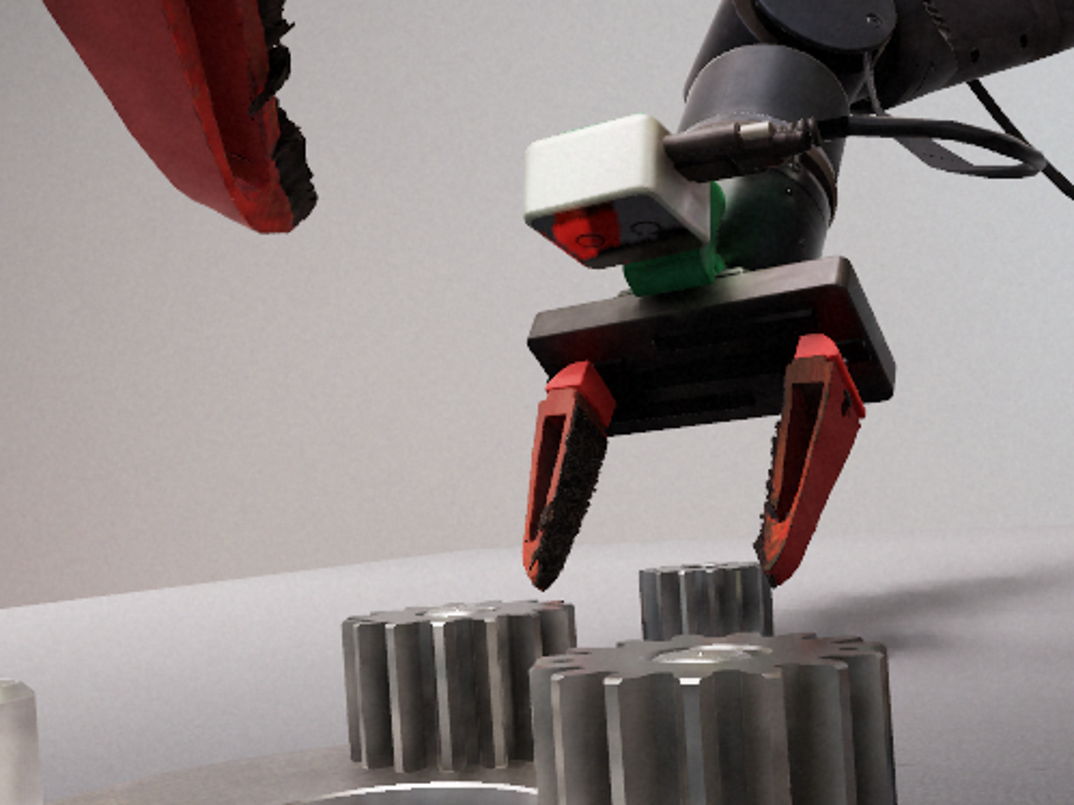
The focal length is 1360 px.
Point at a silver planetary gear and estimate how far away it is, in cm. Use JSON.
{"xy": [803, 801], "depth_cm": 14.9}
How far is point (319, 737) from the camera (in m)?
0.32
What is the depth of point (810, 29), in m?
0.48
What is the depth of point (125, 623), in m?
0.72
